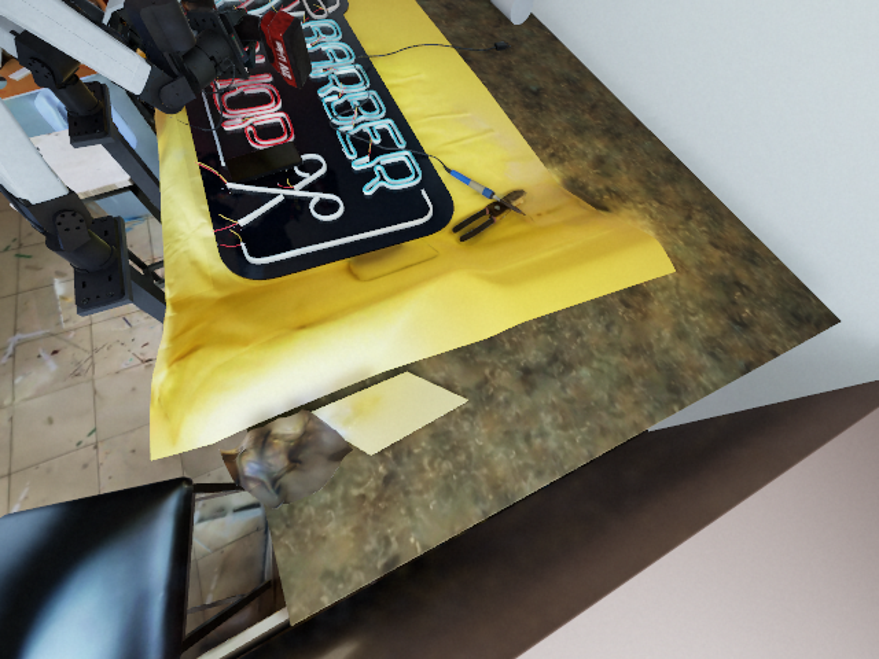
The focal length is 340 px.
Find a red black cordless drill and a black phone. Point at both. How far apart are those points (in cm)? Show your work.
Red black cordless drill: pixel (291, 50), depth ≈ 65.2 cm
Black phone: pixel (246, 166), depth ≈ 76.1 cm
Offset in the image plane ≈ 23.1 cm
Depth offset = 76.1 − 65.2 = 10.9 cm
Total distance = √(offset in the image plane² + depth offset²) = √(23.1² + 10.9²) = 25.5 cm
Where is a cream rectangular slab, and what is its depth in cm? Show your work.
Position in the image: (418, 404)
Edge pixels: (380, 383), (403, 437)
Apparent size = √((403 − 380)² + (437 − 383)²) = 59 px
Physical size ≈ 10.1 cm
Distance from the camera = focal length × physical size / apparent size = 340 × 10.1 / 59 = 58.2 cm
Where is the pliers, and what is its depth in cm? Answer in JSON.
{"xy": [499, 209], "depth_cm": 78.6}
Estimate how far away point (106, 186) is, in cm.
99.0
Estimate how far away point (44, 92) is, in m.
1.283
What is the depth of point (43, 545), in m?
0.733
